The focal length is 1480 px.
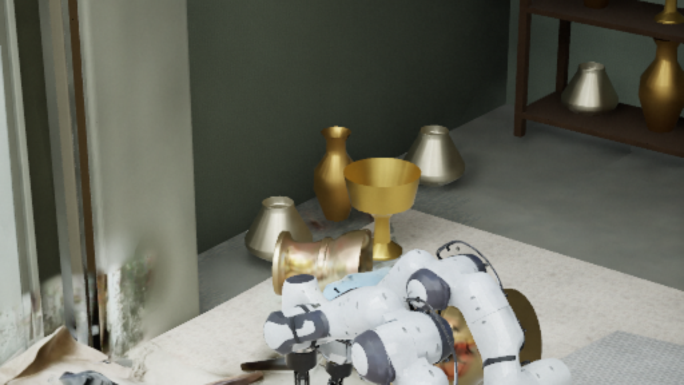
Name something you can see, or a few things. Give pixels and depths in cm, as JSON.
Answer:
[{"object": "dark wooden bar", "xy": [254, 366], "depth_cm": 459.9}]

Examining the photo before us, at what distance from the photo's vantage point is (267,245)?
207.03 inches

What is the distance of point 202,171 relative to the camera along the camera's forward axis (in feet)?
17.678

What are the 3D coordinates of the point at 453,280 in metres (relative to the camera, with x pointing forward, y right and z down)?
(3.498, 0.264, 0.207)

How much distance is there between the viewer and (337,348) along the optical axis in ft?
11.305

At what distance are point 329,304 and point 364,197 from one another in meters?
2.072

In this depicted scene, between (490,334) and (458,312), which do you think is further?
(458,312)

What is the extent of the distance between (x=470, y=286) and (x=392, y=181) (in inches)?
78.42

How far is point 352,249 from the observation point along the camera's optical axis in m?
4.683

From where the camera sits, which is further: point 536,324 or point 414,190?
point 414,190

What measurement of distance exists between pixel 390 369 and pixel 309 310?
428 millimetres

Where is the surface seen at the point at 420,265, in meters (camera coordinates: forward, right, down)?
(3.595, 0.190, 0.177)

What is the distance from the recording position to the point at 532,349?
167.74 inches

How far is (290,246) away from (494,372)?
4.920 feet

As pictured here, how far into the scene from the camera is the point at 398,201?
205.20 inches

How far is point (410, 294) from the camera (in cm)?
351.2

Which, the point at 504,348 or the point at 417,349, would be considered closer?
the point at 417,349

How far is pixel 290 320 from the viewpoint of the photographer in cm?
322.1
